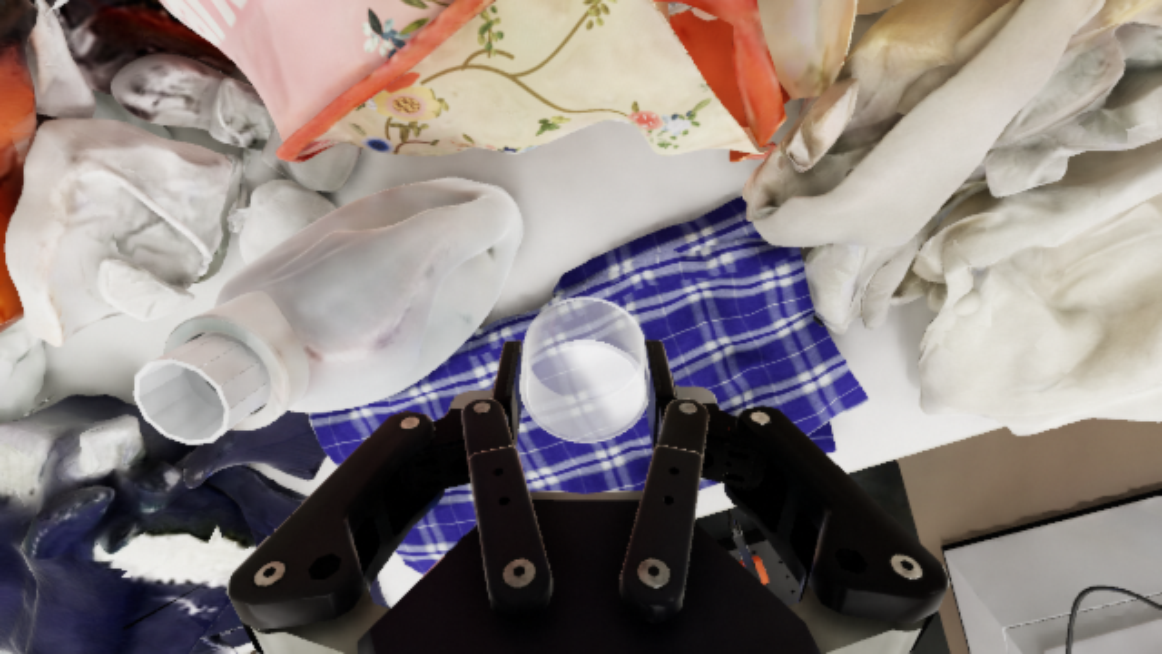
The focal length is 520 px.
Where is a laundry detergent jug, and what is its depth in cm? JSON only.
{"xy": [344, 291], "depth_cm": 25.3}
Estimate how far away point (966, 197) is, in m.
0.35
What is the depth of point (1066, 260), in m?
0.34
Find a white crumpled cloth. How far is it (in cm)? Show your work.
Position in the image: (160, 213)
Endpoints: (90, 324), (141, 129)
Size in the image = sqrt((141 - 90)^2 + (324 - 129)^2) = 202 px
Actual size ≈ 14.9 cm
Distance = focal length * actual size / size in the image = 520 * 14.9 / 202 = 38.4 cm
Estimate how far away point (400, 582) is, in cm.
64.8
